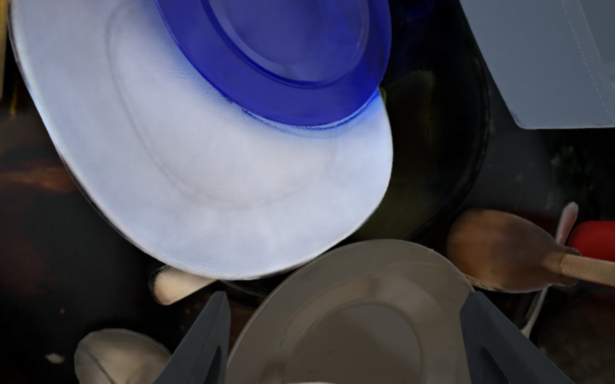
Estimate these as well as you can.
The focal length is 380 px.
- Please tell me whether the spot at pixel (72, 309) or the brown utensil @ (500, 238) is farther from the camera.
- The brown utensil @ (500, 238), by depth.
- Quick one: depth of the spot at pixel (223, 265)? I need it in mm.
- Looks like 212 mm.
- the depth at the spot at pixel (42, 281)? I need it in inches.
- 8 in, roughly.
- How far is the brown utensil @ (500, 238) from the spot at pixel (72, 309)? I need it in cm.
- Roughly 27 cm.
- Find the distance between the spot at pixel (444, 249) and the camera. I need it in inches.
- Approximately 12 in.
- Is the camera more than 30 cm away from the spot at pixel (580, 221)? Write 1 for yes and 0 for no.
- 1
